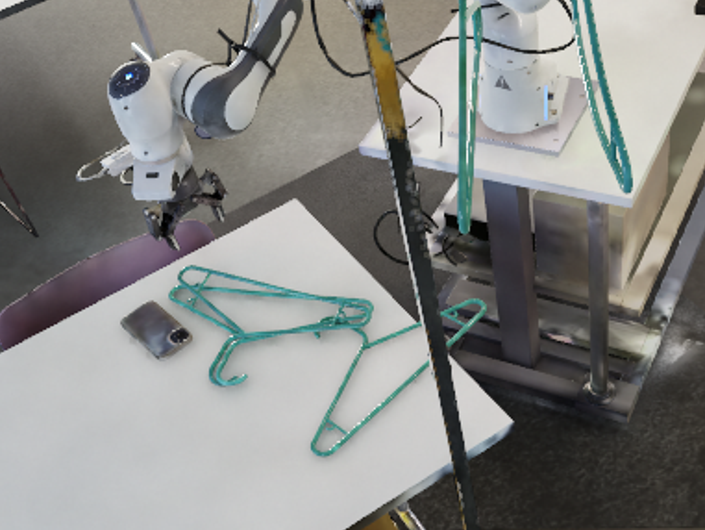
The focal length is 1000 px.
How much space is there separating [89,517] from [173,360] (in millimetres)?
334

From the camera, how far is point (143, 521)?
1.596m

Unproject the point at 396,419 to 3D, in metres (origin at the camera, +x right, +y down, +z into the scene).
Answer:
(0.074, 0.255, 1.647)

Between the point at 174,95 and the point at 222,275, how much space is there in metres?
0.467

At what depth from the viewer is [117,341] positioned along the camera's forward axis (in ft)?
6.241

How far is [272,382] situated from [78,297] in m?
0.554

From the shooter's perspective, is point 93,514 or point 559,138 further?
point 559,138

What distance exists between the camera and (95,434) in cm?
174.7

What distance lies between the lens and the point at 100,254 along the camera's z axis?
207.6cm

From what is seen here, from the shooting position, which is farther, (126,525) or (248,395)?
(248,395)

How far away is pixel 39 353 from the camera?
1.920 m

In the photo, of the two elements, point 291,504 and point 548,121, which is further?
point 548,121

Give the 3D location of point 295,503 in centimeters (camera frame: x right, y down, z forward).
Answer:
(-9.0, 37.4, 156.7)

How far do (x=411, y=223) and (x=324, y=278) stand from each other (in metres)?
0.748

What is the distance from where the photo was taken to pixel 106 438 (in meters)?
1.736

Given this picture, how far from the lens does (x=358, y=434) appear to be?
5.380 ft

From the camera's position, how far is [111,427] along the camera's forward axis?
5.748ft
